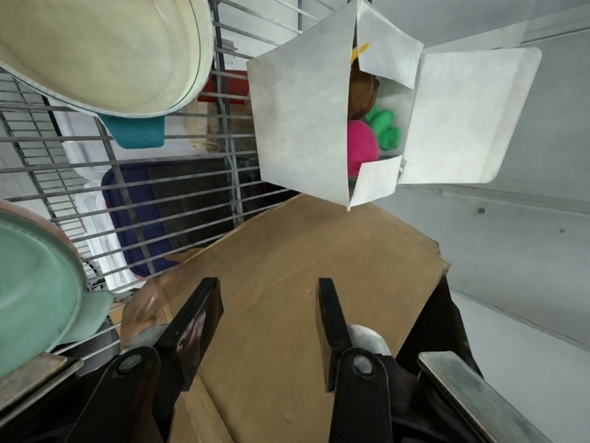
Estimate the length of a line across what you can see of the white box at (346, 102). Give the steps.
True size ≈ 31.6 cm
Opposite edges: (247, 75), (507, 147)
Size in pixels = sqrt((507 - 247)^2 + (147 - 75)^2) = 270 px
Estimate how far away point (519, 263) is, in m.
0.711
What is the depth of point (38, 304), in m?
0.143
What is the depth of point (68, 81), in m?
0.142
